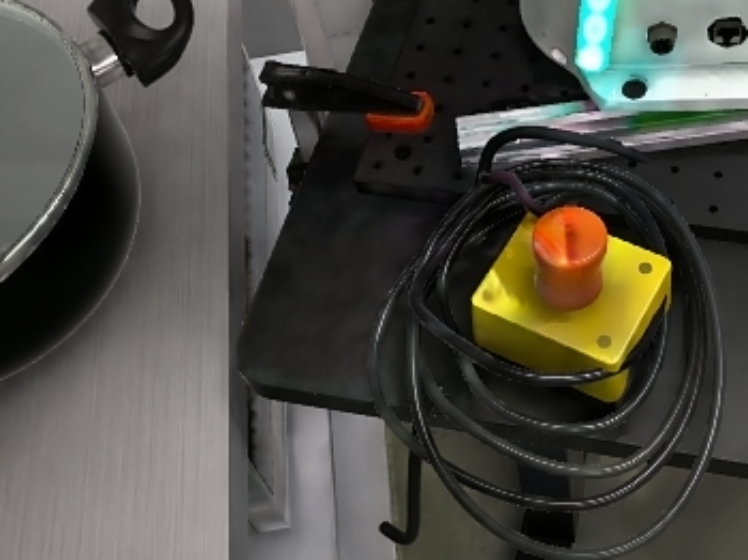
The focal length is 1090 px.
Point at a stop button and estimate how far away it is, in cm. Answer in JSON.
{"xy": [550, 272], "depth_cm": 51.7}
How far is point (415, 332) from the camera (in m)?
0.58
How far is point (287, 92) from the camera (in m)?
0.67
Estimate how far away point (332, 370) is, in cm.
59.9
